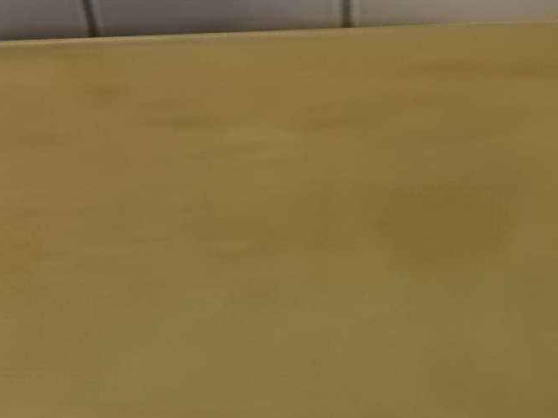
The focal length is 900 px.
Prompt: What's the camera's distance to the spot at [203, 352]? (Unit: cm)
Response: Roughly 27.7 centimetres.

Prompt: How far back from the lens is the spot at [120, 225]? (Unit: cm)
Response: 31.1 centimetres, roughly.

Prompt: I want to know how far the spot at [86, 160] is from the camera. (Unit: cm)
Response: It's 33.2 centimetres away.

Prompt: Please report the distance between the lens and the spot at [398, 252]. (Unit: cm)
Response: Roughly 30.2 centimetres from the viewpoint.

